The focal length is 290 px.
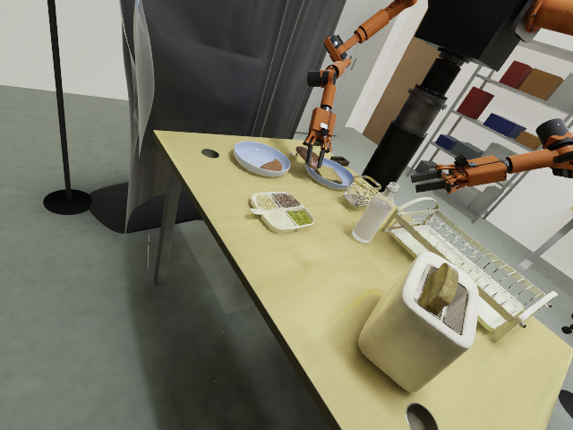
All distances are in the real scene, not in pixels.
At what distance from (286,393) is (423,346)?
35.63 inches

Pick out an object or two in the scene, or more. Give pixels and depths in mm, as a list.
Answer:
- white divided dish (275, 229): 765 mm
- white dish rack (513, 322): 685 mm
- blue plate (255, 158): 1075 mm
- metal wire basket (363, 205): 1050 mm
- white toaster (415, 343): 481 mm

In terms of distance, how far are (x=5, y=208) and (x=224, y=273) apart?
110.1 centimetres

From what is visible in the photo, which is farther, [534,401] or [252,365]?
[252,365]

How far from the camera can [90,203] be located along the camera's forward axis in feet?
5.289

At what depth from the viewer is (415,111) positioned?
114.1 cm

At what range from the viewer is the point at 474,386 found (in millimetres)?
597

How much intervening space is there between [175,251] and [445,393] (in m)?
1.363

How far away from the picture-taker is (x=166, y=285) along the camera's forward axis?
1.384 meters

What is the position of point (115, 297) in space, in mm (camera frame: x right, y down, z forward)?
(-737, 358, 1253)

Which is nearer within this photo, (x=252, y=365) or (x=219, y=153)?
(x=219, y=153)

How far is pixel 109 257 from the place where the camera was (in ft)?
4.584

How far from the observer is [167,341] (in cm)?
118.4

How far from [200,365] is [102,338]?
390 millimetres

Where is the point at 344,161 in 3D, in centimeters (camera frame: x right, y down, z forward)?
(26.3, -24.2, 131.7)

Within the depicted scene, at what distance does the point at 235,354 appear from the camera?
123.9 centimetres

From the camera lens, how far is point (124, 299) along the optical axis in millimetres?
1259

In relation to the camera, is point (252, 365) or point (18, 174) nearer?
point (252, 365)
